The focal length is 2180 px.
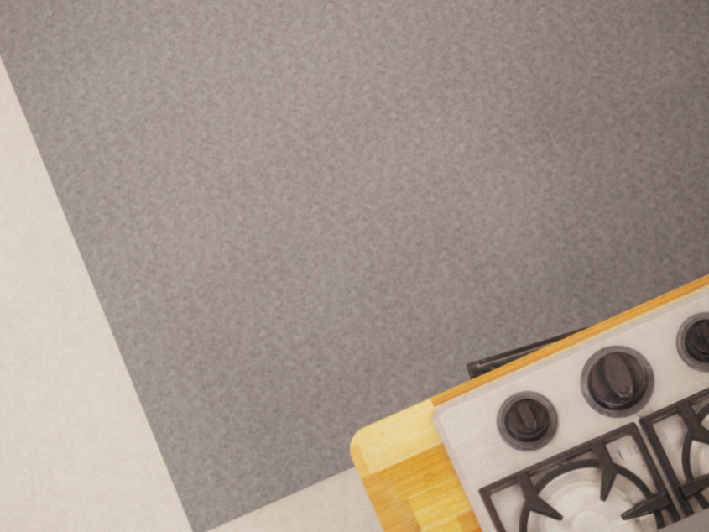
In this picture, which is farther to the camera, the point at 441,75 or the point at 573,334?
the point at 441,75

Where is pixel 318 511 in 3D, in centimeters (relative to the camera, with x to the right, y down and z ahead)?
(-3.8, 25.8, 229.9)

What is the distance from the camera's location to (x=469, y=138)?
2.398m

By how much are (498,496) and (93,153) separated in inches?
34.04

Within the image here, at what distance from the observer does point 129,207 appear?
2414 mm

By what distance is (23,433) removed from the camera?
7.727ft

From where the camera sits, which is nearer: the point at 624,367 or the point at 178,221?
the point at 624,367

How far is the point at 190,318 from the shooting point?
2.371 meters

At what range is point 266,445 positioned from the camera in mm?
2324

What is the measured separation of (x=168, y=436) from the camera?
2.337 m

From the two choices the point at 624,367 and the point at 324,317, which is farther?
the point at 324,317

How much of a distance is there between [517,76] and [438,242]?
8.24 inches

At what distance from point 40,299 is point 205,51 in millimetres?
335

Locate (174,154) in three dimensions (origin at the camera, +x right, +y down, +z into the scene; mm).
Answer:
(-200, -124, 2427)

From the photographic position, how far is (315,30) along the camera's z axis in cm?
245.2

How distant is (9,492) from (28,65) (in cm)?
48.9

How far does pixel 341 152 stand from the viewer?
2.408 m
